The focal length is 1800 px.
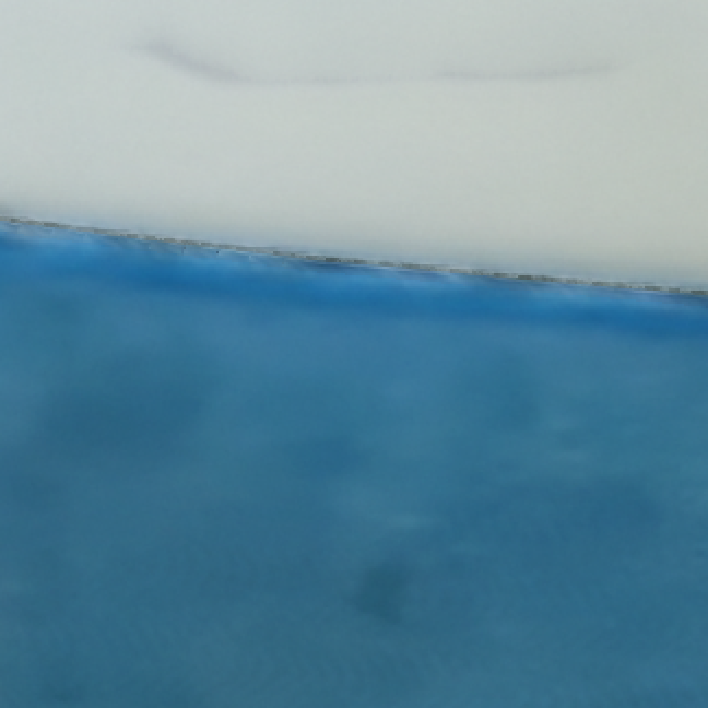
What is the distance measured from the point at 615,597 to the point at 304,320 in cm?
6.3

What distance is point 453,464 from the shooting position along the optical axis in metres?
0.271

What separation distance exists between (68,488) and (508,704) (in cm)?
7.6

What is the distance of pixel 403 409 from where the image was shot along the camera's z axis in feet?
0.886

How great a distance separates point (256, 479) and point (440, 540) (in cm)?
3.0

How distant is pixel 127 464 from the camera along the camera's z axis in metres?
0.277

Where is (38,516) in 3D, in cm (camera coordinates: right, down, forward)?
(-4.9, 2.5, 27.9)

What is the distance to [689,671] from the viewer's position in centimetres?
27.3

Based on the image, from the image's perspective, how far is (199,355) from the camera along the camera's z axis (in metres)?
0.272

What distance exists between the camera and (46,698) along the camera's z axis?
0.933 feet

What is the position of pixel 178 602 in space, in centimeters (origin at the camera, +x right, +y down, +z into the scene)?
(-2.8, 3.9, 28.0)

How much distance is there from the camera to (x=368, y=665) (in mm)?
278

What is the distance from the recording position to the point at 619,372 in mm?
266

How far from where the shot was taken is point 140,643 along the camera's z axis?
282 mm

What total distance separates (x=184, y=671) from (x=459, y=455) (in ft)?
0.185

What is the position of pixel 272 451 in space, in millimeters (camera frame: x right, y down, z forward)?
(-12, 15, 273)
